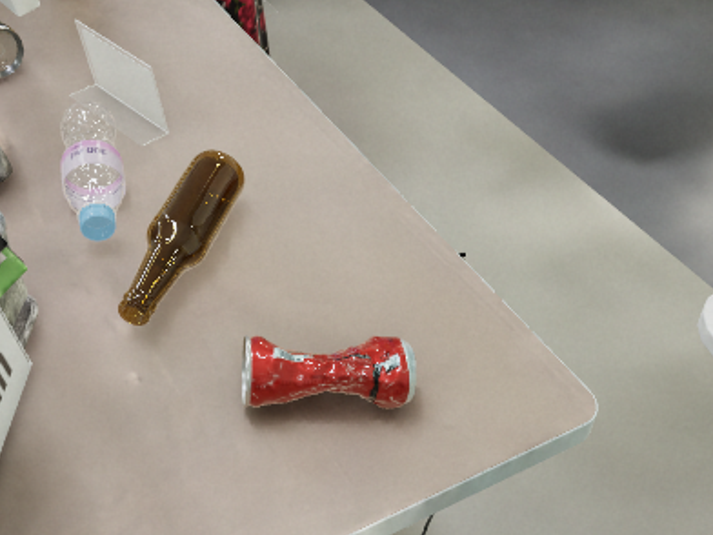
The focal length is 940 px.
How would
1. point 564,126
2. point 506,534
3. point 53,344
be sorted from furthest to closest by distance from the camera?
point 564,126
point 506,534
point 53,344

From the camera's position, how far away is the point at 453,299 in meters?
0.795

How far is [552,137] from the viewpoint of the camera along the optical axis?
2540mm

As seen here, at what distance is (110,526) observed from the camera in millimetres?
615

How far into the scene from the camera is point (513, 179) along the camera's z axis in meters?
2.389

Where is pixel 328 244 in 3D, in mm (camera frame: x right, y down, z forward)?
(-25, -20, 839)

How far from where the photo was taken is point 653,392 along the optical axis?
187.9 centimetres

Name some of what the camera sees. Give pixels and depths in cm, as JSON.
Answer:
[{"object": "brown glass bottle", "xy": [220, 182], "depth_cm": 81.9}, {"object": "clear plastic bottle", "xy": [90, 157], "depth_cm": 82.5}, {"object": "plastic sign", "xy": [115, 82], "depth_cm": 96.8}, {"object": "red crumpled cola can", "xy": [390, 363], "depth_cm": 67.1}]

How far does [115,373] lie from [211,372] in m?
0.072

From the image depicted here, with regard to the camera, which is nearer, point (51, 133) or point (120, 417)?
point (120, 417)

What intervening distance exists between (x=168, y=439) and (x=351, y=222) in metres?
0.285

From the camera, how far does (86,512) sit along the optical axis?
0.622m

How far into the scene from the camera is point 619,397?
1.863 meters

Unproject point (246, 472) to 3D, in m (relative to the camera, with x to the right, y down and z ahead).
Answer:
(-0.077, 0.143, 0.653)

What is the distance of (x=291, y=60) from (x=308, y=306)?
6.829ft

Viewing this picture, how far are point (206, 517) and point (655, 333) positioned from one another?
1566 mm

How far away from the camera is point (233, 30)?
111.4cm

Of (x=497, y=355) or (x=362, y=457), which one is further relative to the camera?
(x=497, y=355)
